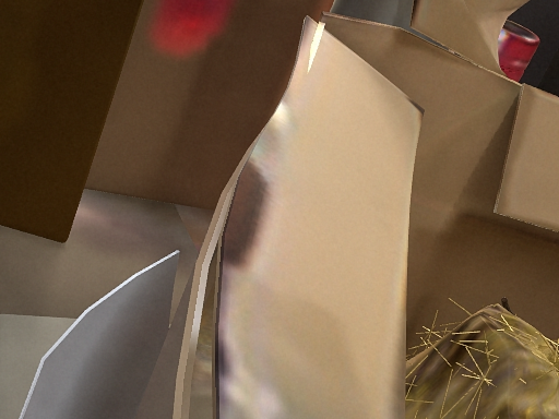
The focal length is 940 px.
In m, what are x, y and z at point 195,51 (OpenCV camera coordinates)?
(-0.071, -0.134, 0.800)

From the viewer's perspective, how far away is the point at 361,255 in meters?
0.367

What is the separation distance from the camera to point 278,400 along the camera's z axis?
258mm

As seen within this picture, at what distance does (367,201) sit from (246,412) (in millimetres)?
187

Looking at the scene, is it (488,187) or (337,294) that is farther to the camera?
(488,187)

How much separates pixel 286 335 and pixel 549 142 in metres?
0.422

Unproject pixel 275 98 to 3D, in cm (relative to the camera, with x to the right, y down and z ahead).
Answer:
(-0.3, -10.0, 84.9)

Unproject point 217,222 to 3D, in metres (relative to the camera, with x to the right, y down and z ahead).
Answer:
(-0.020, 0.004, 0.311)

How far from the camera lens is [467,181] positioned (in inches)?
26.64

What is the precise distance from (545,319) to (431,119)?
213 mm

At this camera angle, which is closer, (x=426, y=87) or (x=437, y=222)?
(x=426, y=87)

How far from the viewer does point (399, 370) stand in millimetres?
319

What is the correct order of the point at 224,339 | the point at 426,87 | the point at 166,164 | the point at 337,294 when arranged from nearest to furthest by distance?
the point at 224,339 → the point at 337,294 → the point at 426,87 → the point at 166,164

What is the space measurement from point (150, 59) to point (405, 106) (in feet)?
0.959

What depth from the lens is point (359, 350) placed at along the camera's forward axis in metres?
0.309

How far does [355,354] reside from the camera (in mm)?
305

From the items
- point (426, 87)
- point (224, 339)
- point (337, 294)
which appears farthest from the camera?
point (426, 87)

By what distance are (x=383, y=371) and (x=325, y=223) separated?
74 millimetres

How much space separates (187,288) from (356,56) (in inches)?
13.21

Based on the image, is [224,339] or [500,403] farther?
[500,403]

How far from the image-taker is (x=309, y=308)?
0.998ft

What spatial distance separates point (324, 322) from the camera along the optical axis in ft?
1.002

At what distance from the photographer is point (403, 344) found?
0.337 m
